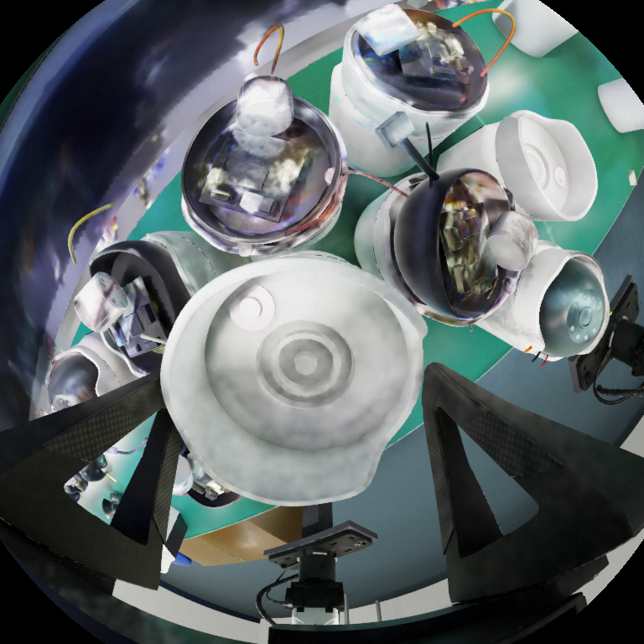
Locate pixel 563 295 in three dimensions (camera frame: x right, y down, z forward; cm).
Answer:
(14.9, -1.6, 11.7)

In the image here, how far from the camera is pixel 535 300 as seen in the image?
13.1cm

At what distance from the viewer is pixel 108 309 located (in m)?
0.10

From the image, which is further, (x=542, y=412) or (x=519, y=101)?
(x=542, y=412)

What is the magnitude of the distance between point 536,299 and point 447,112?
12.1cm

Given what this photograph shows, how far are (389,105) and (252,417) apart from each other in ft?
0.52

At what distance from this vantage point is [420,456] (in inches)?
49.06

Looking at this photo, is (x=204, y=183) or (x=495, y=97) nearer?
(x=204, y=183)

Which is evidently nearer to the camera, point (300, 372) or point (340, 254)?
point (300, 372)

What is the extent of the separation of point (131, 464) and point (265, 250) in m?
0.45

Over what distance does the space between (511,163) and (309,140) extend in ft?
0.40

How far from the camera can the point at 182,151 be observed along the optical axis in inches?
7.94

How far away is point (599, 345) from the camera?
0.781 feet

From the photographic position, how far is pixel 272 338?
0.10m

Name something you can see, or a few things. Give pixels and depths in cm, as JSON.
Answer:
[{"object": "white housing", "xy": [265, 394], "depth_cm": 10.3}]

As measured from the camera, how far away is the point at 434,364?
0.08m

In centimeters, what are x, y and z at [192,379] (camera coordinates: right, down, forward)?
(-4.5, 2.0, 8.4)

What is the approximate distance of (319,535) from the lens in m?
0.35
